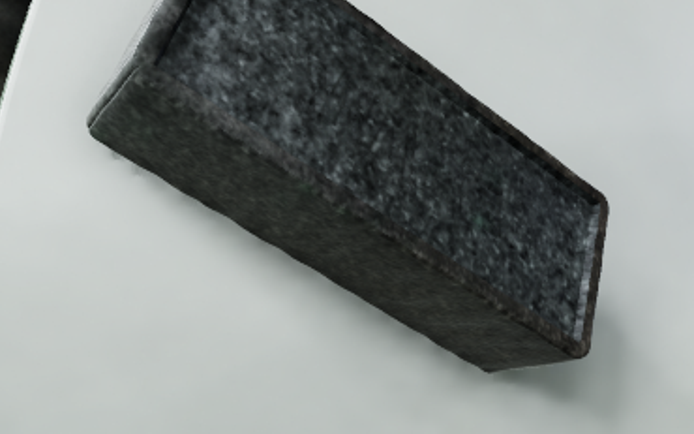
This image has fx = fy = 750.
depth reading for the dark grey eraser at pixel (x=497, y=241): 18.0 cm
camera range to pixel (x=610, y=322): 24.4 cm
range to pixel (x=372, y=94): 17.0 cm
pixel (x=162, y=408) depth from viewpoint: 15.3 cm
pixel (x=286, y=408)-pixel (x=593, y=399) closer to camera: Pixel (x=286, y=408)
